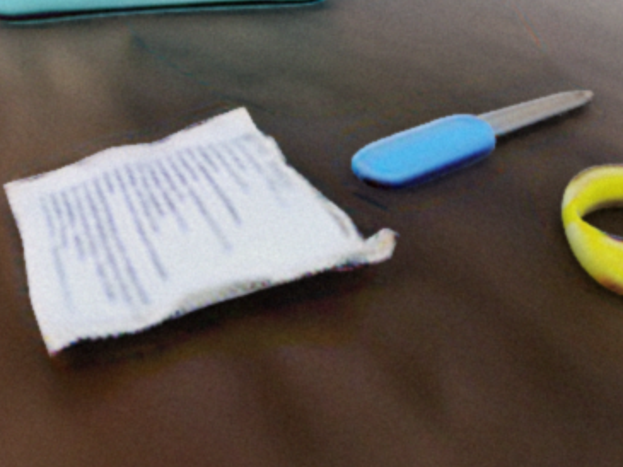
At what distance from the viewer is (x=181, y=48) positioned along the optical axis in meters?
0.164

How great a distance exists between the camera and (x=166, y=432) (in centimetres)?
6.9

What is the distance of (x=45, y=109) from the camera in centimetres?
13.1

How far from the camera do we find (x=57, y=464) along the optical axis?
0.208ft

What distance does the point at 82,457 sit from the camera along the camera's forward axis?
6.5cm

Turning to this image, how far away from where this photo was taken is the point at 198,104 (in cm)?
13.7

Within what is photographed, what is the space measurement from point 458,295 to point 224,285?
3.5cm

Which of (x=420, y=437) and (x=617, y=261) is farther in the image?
(x=617, y=261)

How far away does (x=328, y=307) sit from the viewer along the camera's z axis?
3.52 inches

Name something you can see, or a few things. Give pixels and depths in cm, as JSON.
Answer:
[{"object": "blue handled nail file", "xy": [439, 154], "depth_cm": 12.2}, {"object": "white packet", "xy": [104, 234], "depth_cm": 8.7}]

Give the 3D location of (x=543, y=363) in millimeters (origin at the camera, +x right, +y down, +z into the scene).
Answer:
(32, 17, 85)

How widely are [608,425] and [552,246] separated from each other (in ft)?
0.125

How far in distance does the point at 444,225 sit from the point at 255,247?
0.036 metres

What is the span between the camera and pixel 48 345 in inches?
2.82

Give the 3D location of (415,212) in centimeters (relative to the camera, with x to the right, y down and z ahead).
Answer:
(1.8, -0.4, 11.1)
